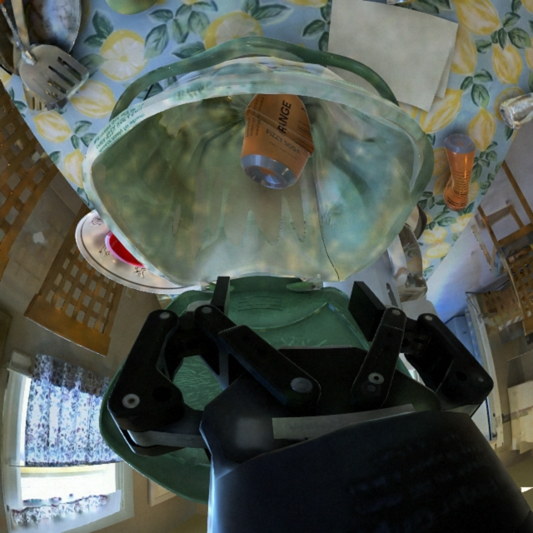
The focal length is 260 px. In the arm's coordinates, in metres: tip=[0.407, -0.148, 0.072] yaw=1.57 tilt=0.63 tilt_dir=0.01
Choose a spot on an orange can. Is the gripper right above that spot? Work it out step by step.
Orange can: pixel (455, 146)
Spot straight below the gripper: (281, 172)
Gap right in the picture ≈ 0.286 m
Gap up in the picture ≈ 0.017 m
Picture right, in the arm's axes = (cos(yaw), sin(yaw)) = (cos(1.57), sin(1.57)) = (0.001, 1.000)
Picture up, in the arm's axes = (-sin(yaw), cos(yaw)) = (-1.000, 0.001)
Move = gap right * picture right + gap up * picture up = 0.286 * (0.001, 1.000) + 0.017 * (-1.000, 0.001) = (-0.017, 0.286) m
Goal = tip + move = (0.407, -0.148) + (-0.017, 0.286) = (0.390, 0.138) m
Length of the move = sqrt((-0.017)^2 + 0.286^2) = 0.287 m
Lined up (within 0.02 m)? 0.287 >= 0.02, so no
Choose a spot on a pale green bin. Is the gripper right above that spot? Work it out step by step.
Pale green bin: pixel (136, 169)
Spot straight below the gripper: (281, 172)
Gap right in the picture ≈ -0.148 m
Gap up in the picture ≈ -0.004 m
Picture right, in the arm's axes = (cos(yaw), sin(yaw)) = (cos(1.57), sin(1.57)) = (0.001, 1.000)
Picture up, in the arm's axes = (-sin(yaw), cos(yaw)) = (-1.000, 0.001)
Move = gap right * picture right + gap up * picture up = -0.148 * (0.001, 1.000) + (-0.004) * (-1.000, 0.001) = (0.004, -0.148) m
Goal = tip + move = (0.407, -0.148) + (0.004, -0.148) = (0.411, -0.296) m
Length of the move = sqrt(0.004^2 + (-0.148)^2) = 0.148 m
Lined up (within 0.02 m)? 0.148 >= 0.02, so no
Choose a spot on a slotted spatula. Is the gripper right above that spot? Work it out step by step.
Slotted spatula: pixel (37, 83)
Spot straight below the gripper: (281, 172)
Gap right in the picture ≈ -0.349 m
Gap up in the picture ≈ 0.092 m
Picture right, in the arm's axes = (cos(yaw), sin(yaw)) = (cos(1.57), sin(1.57)) = (0.001, 1.000)
Picture up, in the arm's axes = (-sin(yaw), cos(yaw)) = (-1.000, 0.001)
Move = gap right * picture right + gap up * picture up = -0.349 * (0.001, 1.000) + 0.092 * (-1.000, 0.001) = (-0.092, -0.349) m
Goal = tip + move = (0.407, -0.148) + (-0.092, -0.349) = (0.315, -0.497) m
Length of the move = sqrt((-0.092)^2 + (-0.349)^2) = 0.361 m
Lined up (within 0.02 m)? 0.361 >= 0.02, so no
